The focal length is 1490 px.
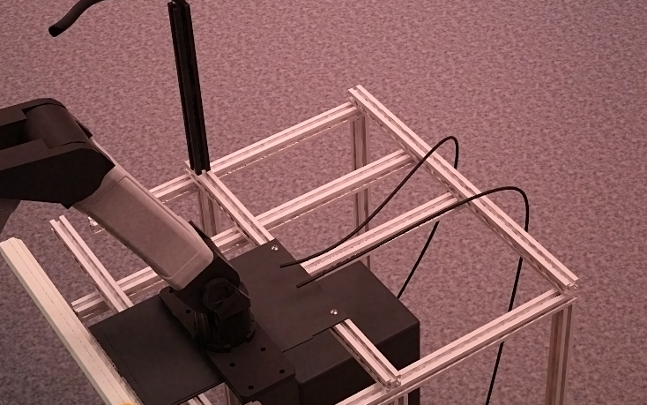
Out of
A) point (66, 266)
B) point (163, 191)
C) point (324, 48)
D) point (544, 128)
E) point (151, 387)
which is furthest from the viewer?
point (324, 48)

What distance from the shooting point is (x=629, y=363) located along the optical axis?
98.18 inches

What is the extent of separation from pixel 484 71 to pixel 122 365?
159.9 cm

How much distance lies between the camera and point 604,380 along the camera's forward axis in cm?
246.9

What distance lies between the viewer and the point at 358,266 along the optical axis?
2.20 meters

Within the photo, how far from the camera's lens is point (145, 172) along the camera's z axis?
2915 millimetres

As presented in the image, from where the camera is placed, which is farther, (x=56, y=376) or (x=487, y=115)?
(x=487, y=115)

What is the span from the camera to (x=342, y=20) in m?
3.26

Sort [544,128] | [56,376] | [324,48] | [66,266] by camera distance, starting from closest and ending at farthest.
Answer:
[56,376], [66,266], [544,128], [324,48]

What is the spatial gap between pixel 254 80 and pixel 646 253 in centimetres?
91.4

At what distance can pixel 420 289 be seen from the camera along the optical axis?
2644 mm

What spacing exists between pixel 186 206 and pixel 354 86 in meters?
0.48

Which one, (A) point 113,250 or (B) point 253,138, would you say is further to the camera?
(B) point 253,138

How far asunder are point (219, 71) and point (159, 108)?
0.547 ft

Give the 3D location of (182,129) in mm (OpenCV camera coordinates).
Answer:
(-286, -148, 3008)

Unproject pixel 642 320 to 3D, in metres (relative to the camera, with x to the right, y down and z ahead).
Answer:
(0.549, 0.203, 2.565)

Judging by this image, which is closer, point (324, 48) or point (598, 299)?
point (598, 299)

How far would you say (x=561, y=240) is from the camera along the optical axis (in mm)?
2720

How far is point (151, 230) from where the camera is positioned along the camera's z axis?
59.29 inches

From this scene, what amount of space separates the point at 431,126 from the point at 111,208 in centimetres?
158.6

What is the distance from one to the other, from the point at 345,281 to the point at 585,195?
31.19 inches

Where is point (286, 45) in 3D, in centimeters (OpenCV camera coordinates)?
(-7.9, -33.7, 320.3)

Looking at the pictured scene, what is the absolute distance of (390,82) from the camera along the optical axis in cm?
309.1
